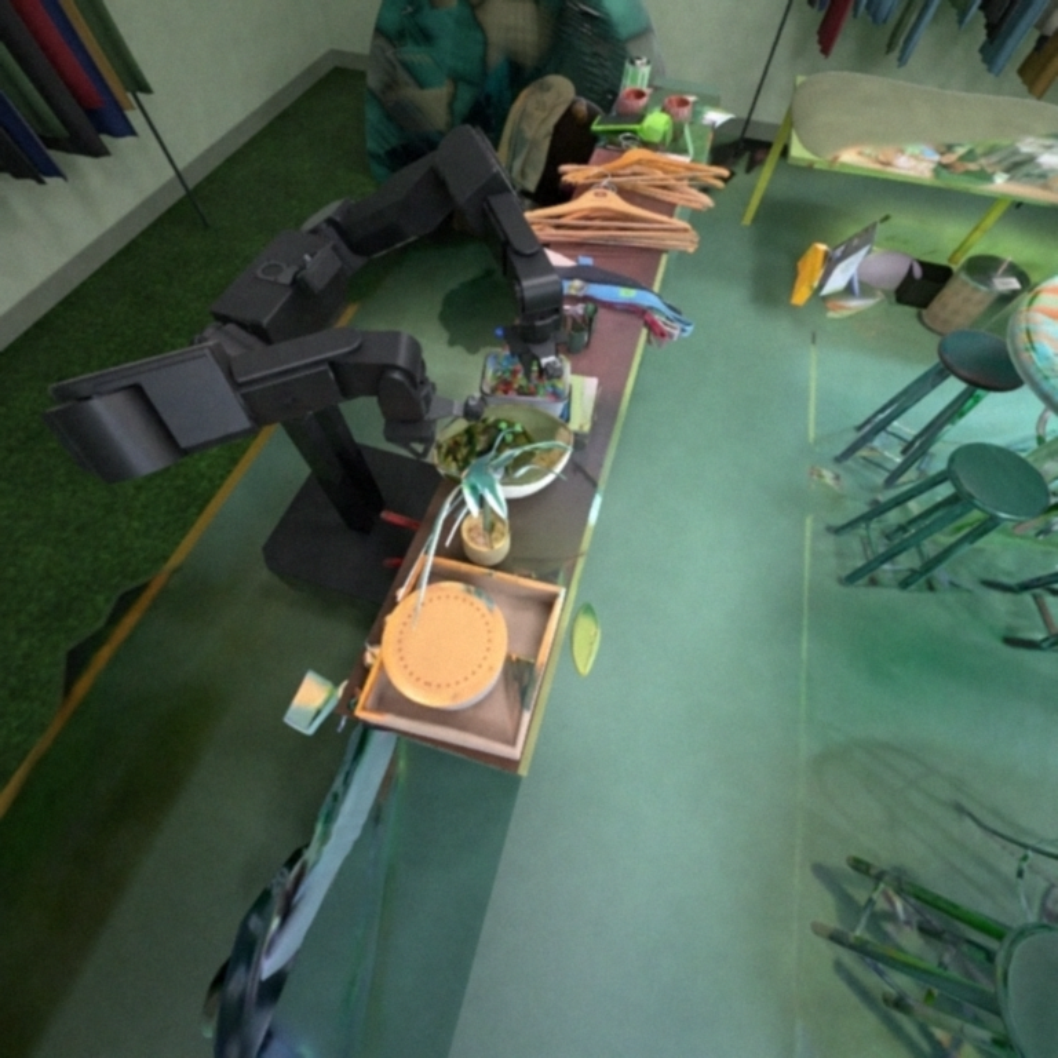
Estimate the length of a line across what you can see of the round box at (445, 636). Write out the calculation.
Real size ≈ 16.0 cm
Edge pixels: (428, 705), (459, 582)
Size in pixels = √((459 − 428)² + (705 − 582)²) = 127 px
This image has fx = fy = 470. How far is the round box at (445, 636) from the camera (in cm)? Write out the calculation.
Distance from the camera = focal length × real size / size in pixels = 470 × 16.0 / 127 = 59.2 cm
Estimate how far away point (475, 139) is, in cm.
77.3
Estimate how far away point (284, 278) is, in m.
0.871
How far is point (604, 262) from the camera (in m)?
1.205
